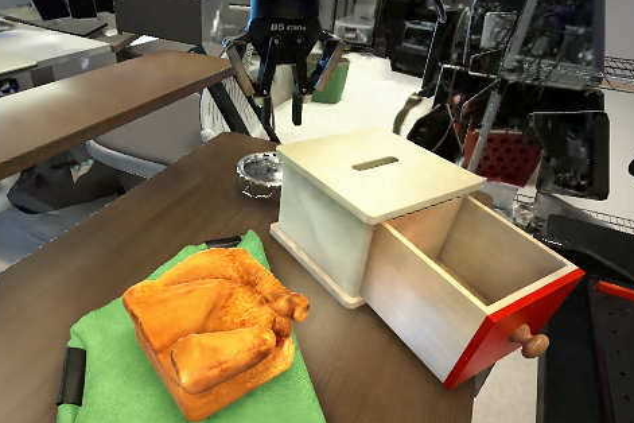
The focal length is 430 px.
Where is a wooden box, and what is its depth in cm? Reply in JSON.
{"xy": [378, 174], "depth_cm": 41.4}
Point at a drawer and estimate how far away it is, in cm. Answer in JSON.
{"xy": [416, 284], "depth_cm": 34.9}
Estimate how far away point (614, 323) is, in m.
0.393
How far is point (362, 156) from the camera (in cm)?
44.4
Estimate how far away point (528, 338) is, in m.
0.334
